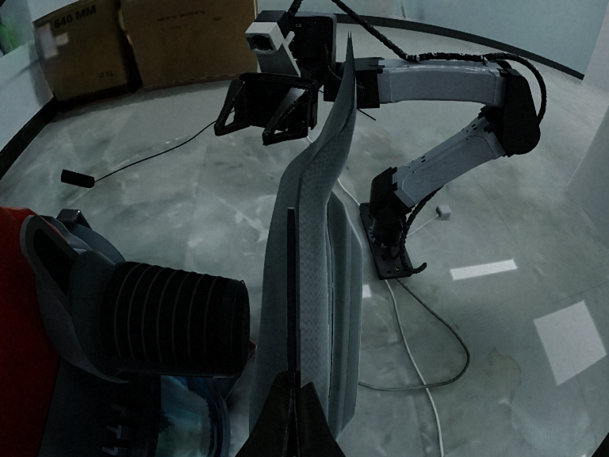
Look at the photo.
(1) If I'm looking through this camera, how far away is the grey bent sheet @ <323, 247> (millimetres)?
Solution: 112 mm
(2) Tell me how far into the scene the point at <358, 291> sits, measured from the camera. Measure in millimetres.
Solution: 301 mm
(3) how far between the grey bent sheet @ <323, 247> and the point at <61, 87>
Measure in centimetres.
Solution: 173.3 cm
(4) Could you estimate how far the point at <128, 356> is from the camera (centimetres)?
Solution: 10.6 cm
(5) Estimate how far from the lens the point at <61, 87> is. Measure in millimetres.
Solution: 1064 mm
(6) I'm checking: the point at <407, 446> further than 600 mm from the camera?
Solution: no
